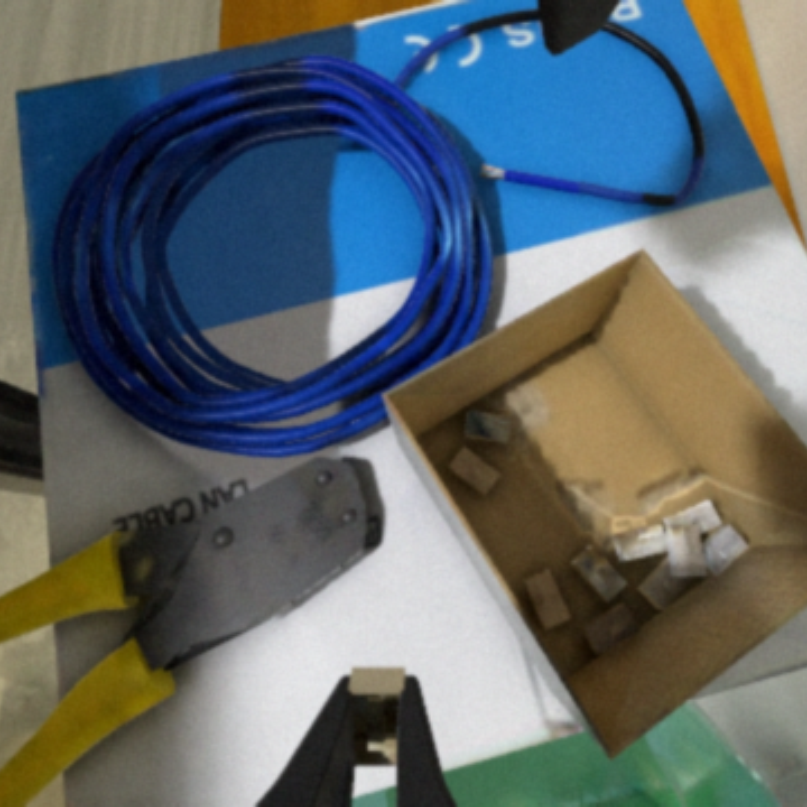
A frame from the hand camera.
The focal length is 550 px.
The lateral and vertical move bringing the gripper in line with the blue cable coil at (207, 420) is 9 cm left and 1 cm up.
For the jaws to reach the small cardboard box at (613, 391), they need to travel 10 cm right, 1 cm up and 16 cm forward.
The distance from the fingertips to the small pinkish-brown block at (480, 474) is 13 cm.
